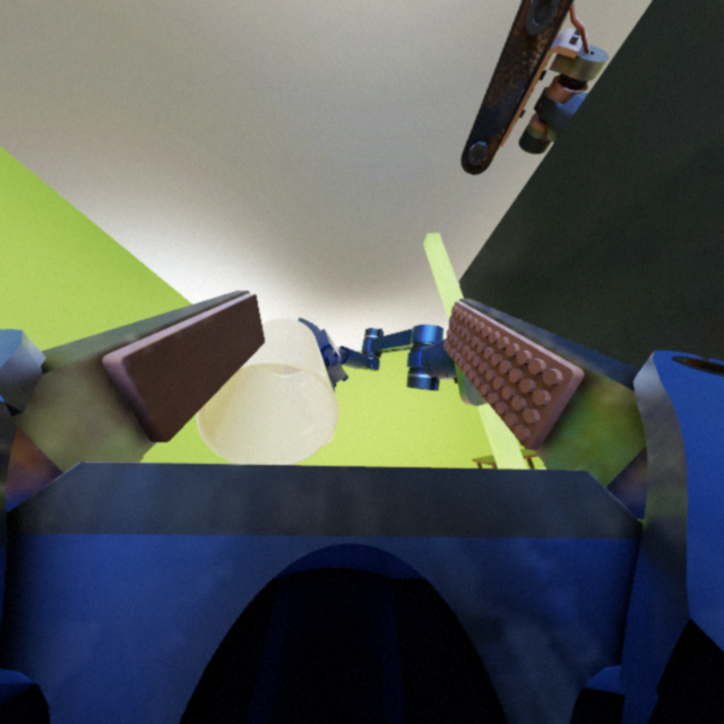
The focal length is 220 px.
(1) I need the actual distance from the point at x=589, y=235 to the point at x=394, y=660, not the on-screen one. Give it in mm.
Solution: 252 mm
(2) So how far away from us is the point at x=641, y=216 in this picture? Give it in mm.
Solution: 135 mm
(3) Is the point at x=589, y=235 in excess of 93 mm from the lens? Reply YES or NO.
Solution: YES
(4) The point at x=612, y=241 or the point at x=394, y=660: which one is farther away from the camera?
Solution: the point at x=612, y=241
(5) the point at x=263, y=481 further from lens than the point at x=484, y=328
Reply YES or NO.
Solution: NO
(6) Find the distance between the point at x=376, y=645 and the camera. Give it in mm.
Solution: 14 mm
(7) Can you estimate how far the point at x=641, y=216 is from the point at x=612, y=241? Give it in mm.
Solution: 17 mm
